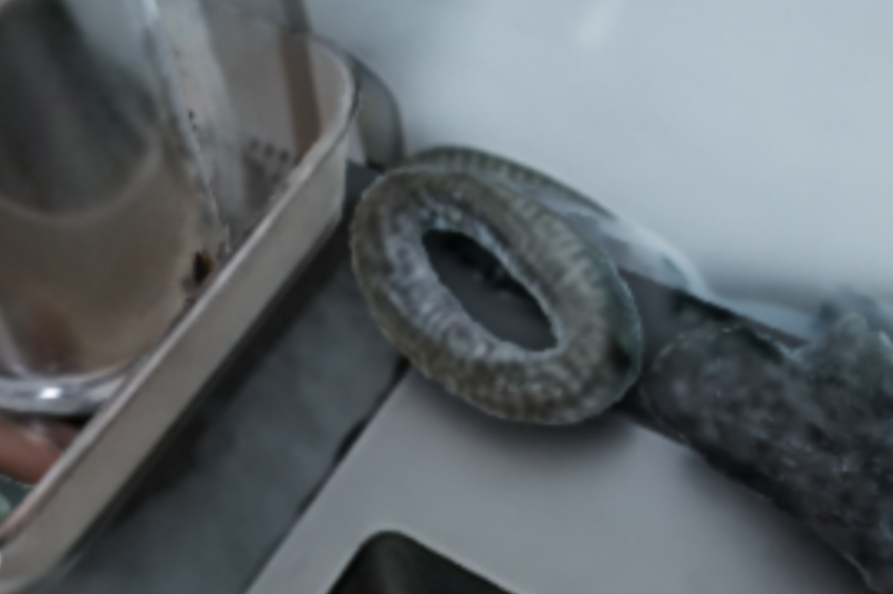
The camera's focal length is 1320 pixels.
What would a ruler say the ring scourer at (609,340) is, lengthwise? Spell it out. -> one hundred sixteen millimetres
Could you estimate how far the ring scourer at (609,340) is from the camera? Spell it out. -> four hundred nineteen millimetres
